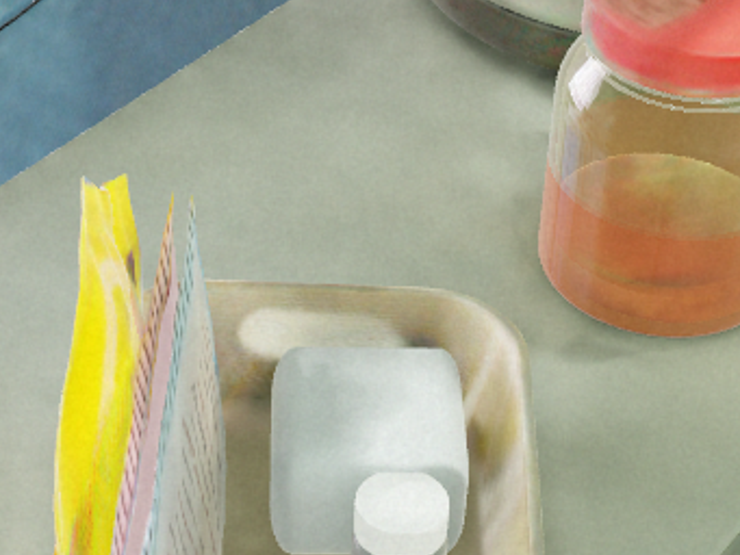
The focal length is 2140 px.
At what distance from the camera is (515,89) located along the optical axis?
0.97 m

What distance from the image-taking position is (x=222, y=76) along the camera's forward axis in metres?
0.97

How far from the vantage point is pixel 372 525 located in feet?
2.25

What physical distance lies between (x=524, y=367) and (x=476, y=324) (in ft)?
0.11

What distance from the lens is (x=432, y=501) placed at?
0.70 m

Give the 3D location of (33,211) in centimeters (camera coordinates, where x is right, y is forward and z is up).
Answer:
(-13.7, 88.3, 2.7)

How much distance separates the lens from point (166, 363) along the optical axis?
68.0cm

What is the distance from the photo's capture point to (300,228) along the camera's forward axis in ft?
2.89

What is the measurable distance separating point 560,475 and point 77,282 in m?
0.21

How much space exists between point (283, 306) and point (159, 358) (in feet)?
0.27

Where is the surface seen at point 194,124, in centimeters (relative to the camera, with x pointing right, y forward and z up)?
(-7.7, 93.6, 6.7)

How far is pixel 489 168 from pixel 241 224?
114 mm

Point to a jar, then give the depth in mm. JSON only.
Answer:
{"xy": [634, 243], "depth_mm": 808}

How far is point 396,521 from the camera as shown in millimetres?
688

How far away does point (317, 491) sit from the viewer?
705mm
